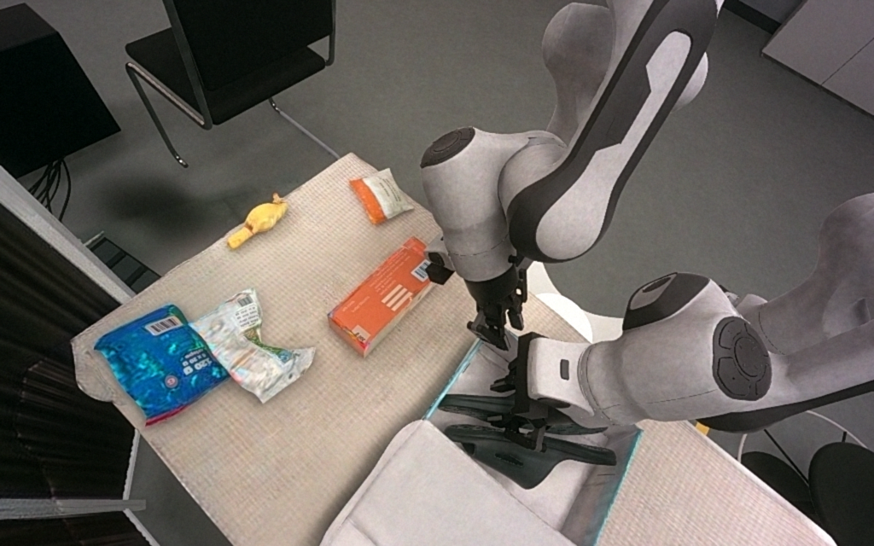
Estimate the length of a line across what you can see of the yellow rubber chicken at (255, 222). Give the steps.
True size ≈ 13.0 cm
Opposite edges: (227, 244), (285, 201)
Apparent size = sqrt((285 - 227)^2 + (244 - 201)^2) = 72 px
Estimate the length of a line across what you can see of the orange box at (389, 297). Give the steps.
True size ≈ 9.4 cm
Opposite edges: (368, 277), (406, 314)
Apparent size = sqrt((406 - 368)^2 + (314 - 277)^2) = 53 px
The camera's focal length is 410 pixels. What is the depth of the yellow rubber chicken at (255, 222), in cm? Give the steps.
Depth = focal length * true size / apparent size = 410 * 13.0 / 72 = 74.0 cm
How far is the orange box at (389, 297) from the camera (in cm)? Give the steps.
Depth = focal length * true size / apparent size = 410 * 9.4 / 53 = 72.7 cm
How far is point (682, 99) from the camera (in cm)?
62.1
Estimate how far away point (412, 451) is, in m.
0.567
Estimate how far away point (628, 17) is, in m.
0.329
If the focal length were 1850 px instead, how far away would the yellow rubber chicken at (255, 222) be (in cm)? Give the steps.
Depth = focal length * true size / apparent size = 1850 * 13.0 / 72 = 334.0 cm
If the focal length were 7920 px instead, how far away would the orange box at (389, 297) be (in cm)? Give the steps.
Depth = focal length * true size / apparent size = 7920 * 9.4 / 53 = 1404.7 cm
